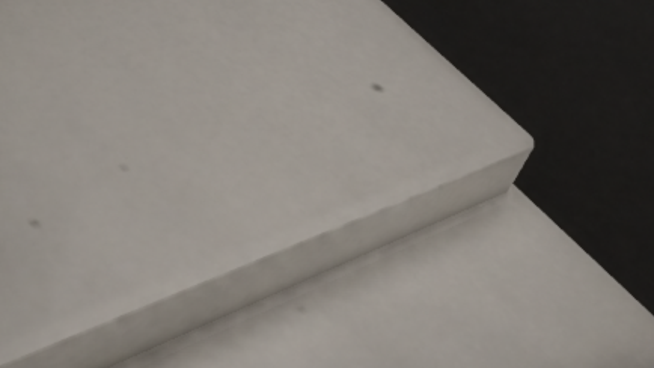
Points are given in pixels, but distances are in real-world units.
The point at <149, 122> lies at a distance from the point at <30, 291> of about 4.3 centimetres.
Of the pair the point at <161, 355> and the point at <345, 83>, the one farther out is the point at <345, 83>.
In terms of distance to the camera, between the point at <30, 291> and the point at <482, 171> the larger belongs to the point at <482, 171>.
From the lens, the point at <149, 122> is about 18.3 centimetres away.
